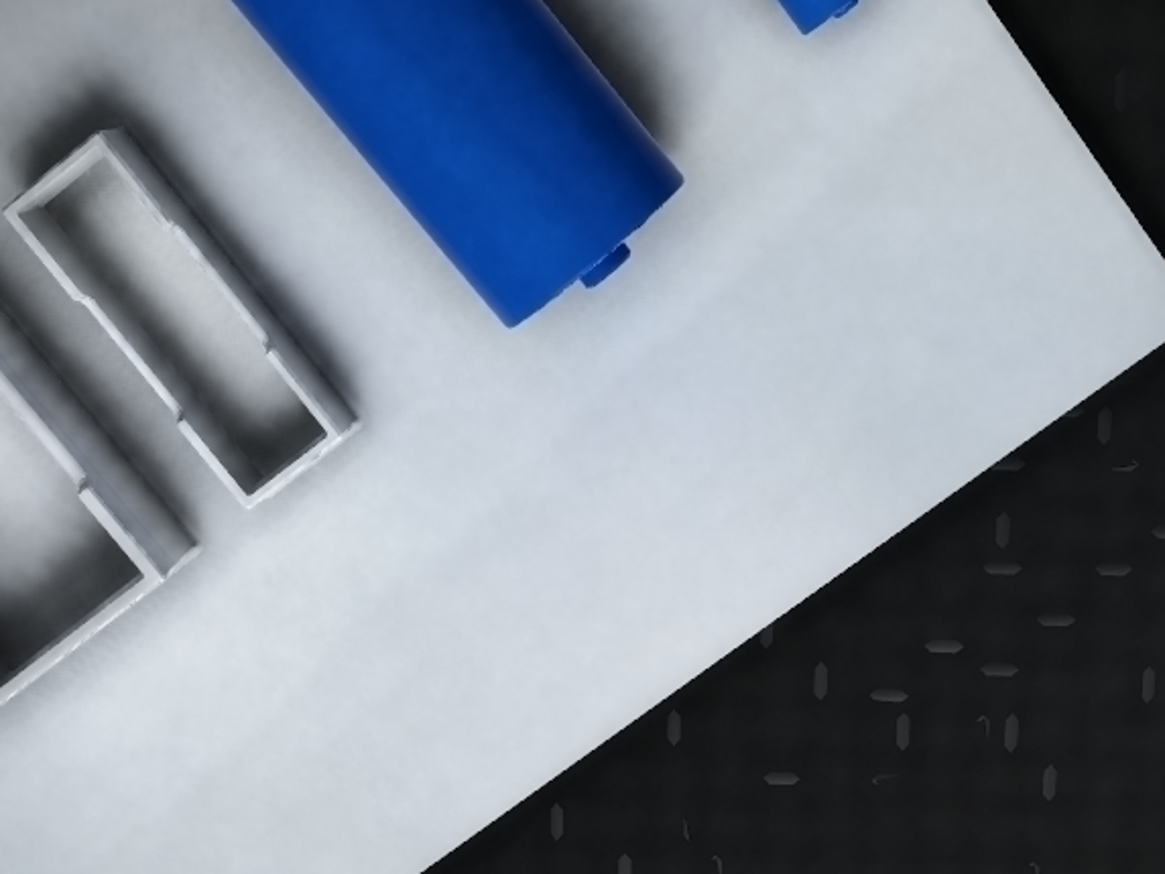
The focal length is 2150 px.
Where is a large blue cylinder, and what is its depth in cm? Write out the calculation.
Location: (442, 118)
Edge pixels: (368, 163), (550, 10)
Size in pixels = sqrt((550 - 368)^2 + (163 - 10)^2) = 238 px
True size: about 3.2 cm
Distance = focal length * true size / size in pixels = 2150 * 3.2 / 238 = 28.9 cm
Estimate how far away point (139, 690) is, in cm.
33.6
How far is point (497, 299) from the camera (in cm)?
29.3
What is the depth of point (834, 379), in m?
0.32
